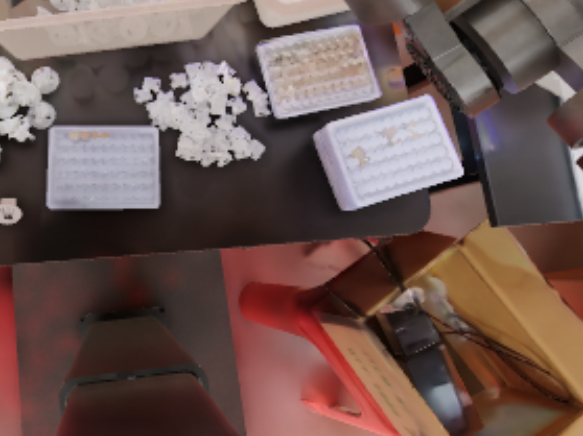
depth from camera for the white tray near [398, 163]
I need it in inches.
27.4

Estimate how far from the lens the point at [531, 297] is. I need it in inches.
39.0

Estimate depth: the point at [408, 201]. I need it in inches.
29.5

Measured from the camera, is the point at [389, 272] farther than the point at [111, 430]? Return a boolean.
true

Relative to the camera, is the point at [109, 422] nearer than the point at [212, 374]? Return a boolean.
true

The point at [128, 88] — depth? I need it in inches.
26.0

